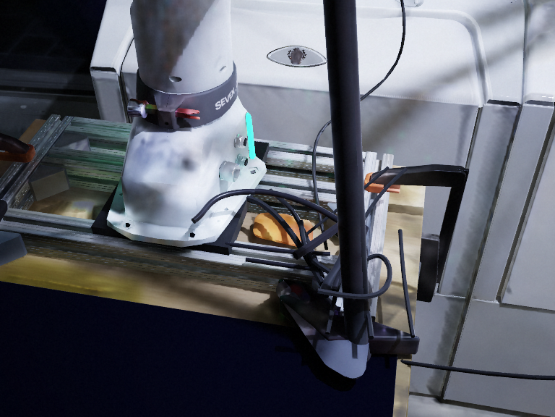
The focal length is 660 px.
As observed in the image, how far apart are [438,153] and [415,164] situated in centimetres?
4.3

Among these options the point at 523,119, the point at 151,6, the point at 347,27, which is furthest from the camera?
the point at 523,119

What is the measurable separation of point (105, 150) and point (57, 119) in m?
0.090

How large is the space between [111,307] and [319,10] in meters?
0.603

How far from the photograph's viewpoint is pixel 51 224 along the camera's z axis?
81.7 centimetres

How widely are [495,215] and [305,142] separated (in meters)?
0.348

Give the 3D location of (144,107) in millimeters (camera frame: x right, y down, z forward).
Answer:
(-149, -113, 740)

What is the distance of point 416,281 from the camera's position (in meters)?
0.786

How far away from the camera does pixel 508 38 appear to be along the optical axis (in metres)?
1.019

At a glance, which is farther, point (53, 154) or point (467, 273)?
point (467, 273)

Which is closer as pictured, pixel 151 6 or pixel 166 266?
pixel 151 6

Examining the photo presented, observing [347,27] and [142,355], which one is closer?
[347,27]

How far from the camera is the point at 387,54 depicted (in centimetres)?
102.6

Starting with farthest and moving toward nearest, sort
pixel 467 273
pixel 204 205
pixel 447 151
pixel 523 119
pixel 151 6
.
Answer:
pixel 467 273 → pixel 447 151 → pixel 523 119 → pixel 204 205 → pixel 151 6

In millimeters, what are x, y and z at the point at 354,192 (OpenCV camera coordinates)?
(69, -15, 596)

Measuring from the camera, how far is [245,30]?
41.83 inches

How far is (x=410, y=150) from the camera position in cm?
107.4

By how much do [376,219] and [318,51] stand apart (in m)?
0.354

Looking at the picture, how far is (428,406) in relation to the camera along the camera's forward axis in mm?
1518

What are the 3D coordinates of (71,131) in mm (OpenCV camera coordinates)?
(-295, -110, 948)

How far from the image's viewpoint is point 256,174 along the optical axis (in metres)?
0.843

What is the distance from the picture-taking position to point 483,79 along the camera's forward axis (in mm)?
1004

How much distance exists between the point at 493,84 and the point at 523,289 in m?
0.425
